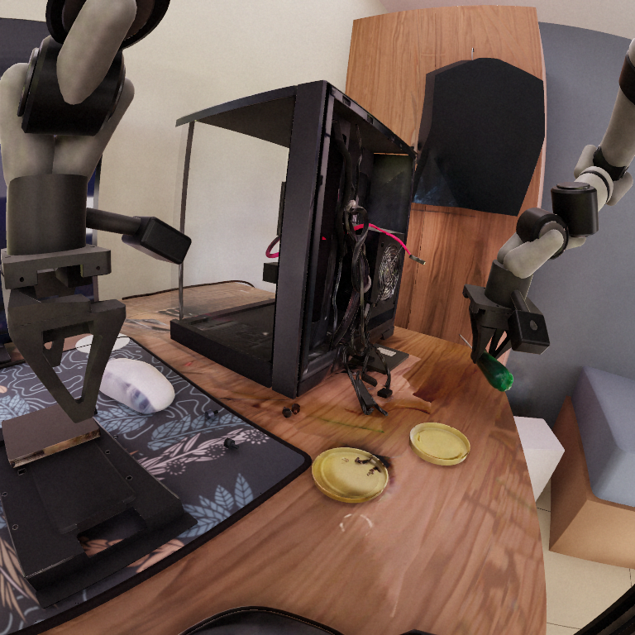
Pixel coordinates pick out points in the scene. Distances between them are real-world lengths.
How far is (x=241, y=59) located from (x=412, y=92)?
0.788 meters

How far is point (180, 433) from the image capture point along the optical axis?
294mm

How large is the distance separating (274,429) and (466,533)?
217 mm

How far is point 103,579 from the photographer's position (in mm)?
127

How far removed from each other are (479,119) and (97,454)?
4.725ft

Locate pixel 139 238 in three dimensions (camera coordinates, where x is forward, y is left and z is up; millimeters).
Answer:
(197, 123, 55)

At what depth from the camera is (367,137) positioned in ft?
1.655

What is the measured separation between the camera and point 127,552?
0.497ft

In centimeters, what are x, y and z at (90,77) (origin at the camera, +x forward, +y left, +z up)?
(9.8, 10.8, 11.5)

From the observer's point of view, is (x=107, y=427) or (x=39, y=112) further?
(x=107, y=427)

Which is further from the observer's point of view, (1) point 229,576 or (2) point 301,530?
(2) point 301,530

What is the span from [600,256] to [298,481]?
6.505ft

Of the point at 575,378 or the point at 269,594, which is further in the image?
the point at 575,378

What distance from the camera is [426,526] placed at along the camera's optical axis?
215 mm

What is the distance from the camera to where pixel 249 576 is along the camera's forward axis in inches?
6.38

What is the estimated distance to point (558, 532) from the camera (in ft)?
2.714

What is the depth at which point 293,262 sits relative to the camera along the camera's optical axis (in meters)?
0.354
